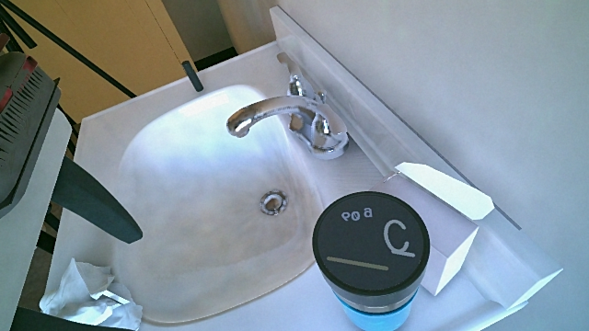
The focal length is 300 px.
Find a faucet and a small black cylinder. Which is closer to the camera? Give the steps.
Faucet: at (247, 119), depth ≈ 40.0 cm
Small black cylinder: at (185, 63), depth ≈ 56.2 cm
Comparison: 40.0 < 56.2
Closer: faucet
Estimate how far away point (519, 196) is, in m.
0.223
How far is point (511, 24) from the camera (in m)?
0.176
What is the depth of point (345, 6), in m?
0.357
